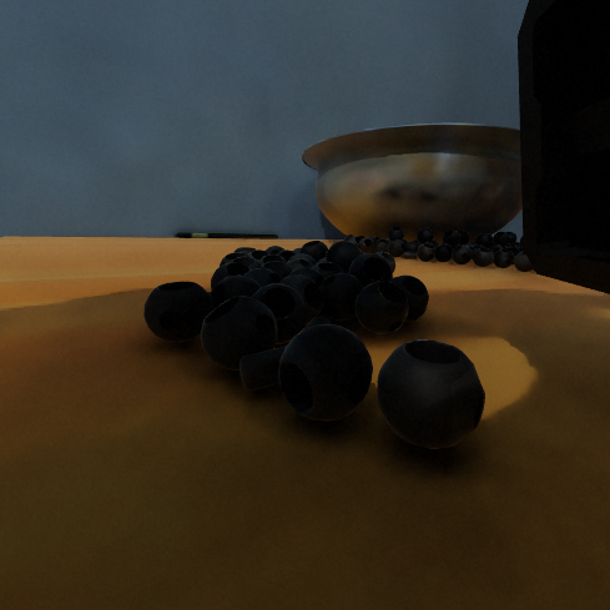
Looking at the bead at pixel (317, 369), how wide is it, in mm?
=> 18 mm
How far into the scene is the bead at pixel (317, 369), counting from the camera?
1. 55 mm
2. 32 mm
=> 1
